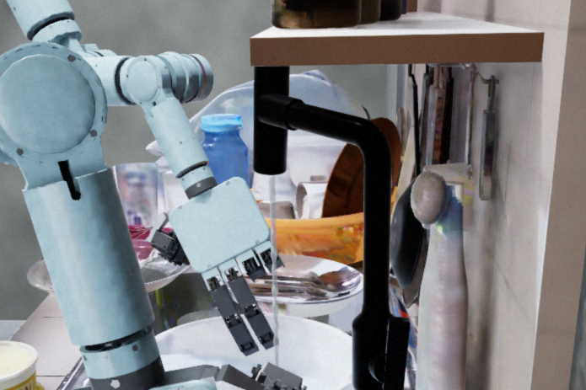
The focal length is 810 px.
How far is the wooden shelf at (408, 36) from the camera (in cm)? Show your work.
Real span ≈ 20.0 cm
Opposite edges: (249, 39), (543, 34)
Span in the image = √((543 − 249)² + (39 − 34)²) = 294 px
Distance = focal length × real span / span in the image = 810 × 20.0 / 294 = 55.1 cm
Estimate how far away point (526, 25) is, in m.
0.600
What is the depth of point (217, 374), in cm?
45.3
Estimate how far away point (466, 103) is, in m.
0.897
